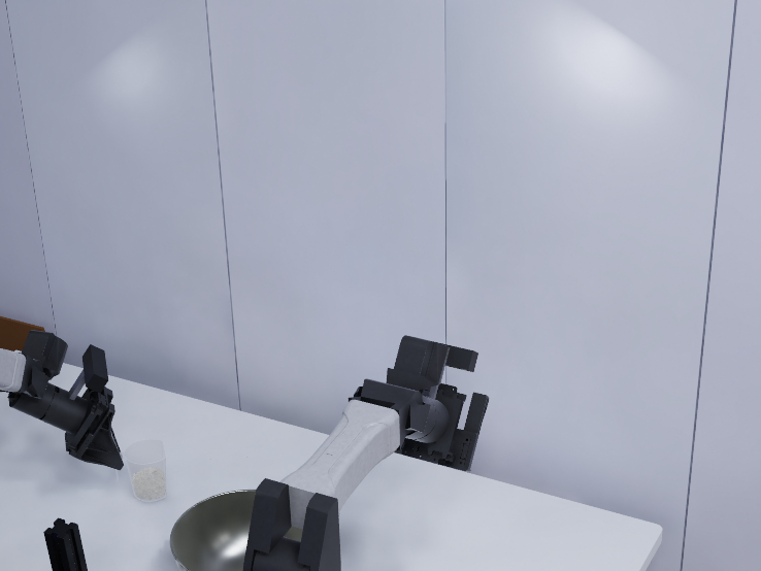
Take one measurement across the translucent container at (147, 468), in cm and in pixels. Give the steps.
Physical size ≈ 9.7 cm
Edge pixels: (139, 441), (158, 499)
Apparent size = √((158 − 139)² + (499 − 441)²) = 61 px
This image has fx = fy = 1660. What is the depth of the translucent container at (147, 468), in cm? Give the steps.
Depth = focal length × physical size ÷ apparent size = 1660 × 9.7 ÷ 61 = 264.0 cm
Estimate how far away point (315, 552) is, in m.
1.775
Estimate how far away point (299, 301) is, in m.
2.677
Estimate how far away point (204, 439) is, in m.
2.720
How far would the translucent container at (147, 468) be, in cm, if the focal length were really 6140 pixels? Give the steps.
Depth = focal length × physical size ÷ apparent size = 6140 × 9.7 ÷ 61 = 976.4 cm
